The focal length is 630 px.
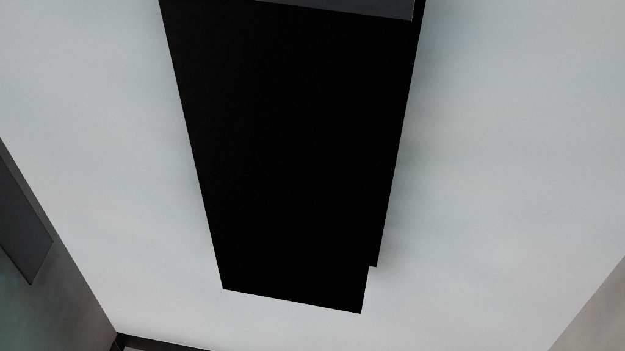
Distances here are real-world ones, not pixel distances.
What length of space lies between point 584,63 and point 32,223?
0.95 m

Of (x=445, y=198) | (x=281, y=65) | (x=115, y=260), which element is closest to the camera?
(x=281, y=65)

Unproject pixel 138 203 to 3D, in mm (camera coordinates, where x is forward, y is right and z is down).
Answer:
(1101, -304, 48)

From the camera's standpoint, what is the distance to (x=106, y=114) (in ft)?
3.01

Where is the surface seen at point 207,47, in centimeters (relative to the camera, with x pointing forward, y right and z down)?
(63.0, -10.5, -12.8)

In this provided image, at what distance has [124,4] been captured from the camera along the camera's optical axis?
74.3 centimetres

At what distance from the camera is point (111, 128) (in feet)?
3.09

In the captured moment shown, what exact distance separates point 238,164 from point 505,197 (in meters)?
0.39

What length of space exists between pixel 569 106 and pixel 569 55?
0.08 metres

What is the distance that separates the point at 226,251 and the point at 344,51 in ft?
1.52

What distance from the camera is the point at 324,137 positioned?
2.317 feet

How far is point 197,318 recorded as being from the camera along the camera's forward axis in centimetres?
146.6

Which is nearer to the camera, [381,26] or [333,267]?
[381,26]

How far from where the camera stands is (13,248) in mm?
1103

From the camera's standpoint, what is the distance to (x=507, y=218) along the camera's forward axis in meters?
0.93

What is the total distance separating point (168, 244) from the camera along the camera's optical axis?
1202 millimetres

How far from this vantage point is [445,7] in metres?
0.66

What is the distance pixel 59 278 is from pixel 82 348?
0.25 metres

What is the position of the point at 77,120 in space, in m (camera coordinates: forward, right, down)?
(0.944, -0.351, -0.082)

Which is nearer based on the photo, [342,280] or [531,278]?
[342,280]

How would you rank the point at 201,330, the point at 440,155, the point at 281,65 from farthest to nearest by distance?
the point at 201,330
the point at 440,155
the point at 281,65

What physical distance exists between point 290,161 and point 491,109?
252 mm

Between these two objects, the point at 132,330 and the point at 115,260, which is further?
the point at 132,330
